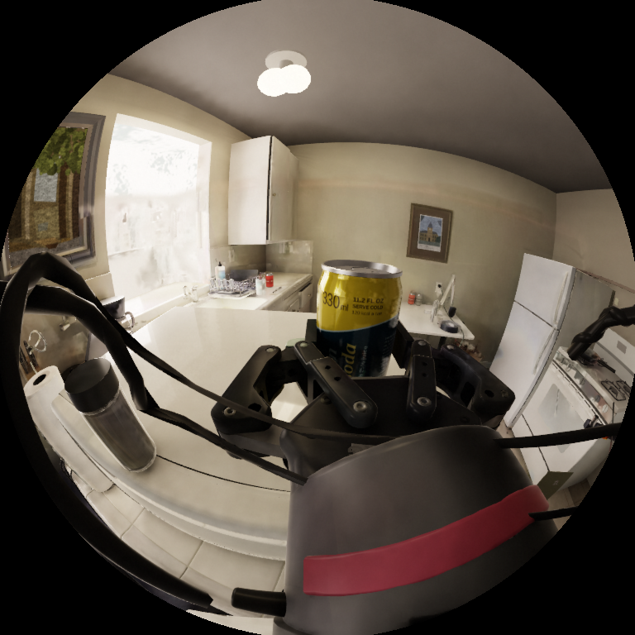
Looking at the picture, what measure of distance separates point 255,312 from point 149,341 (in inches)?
8.66

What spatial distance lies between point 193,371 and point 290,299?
1637 mm

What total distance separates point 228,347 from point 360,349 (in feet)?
0.788

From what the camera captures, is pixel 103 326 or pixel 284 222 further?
pixel 284 222

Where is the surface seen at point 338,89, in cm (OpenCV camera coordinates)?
(13.5, -146.3, 88.2)

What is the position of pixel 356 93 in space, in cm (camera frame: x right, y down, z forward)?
(25.7, -146.7, 90.2)

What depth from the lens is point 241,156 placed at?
4.701 ft

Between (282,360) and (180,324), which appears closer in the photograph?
(282,360)

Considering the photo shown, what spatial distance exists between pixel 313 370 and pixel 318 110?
1.938 meters

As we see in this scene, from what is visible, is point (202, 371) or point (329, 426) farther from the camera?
point (202, 371)

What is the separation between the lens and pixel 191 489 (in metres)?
0.114

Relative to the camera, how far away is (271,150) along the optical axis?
4.501ft

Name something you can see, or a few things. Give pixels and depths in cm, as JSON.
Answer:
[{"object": "dish rack", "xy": [245, 291], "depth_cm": 168.0}, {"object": "shaker", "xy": [140, 455], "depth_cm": 11.1}]

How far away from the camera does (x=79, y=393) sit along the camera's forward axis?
7.3 cm

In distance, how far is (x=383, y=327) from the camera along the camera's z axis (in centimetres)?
12.8

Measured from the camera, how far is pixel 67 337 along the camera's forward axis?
0.538 m

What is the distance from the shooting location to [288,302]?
183.6 centimetres

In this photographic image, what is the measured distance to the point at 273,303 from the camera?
1481mm
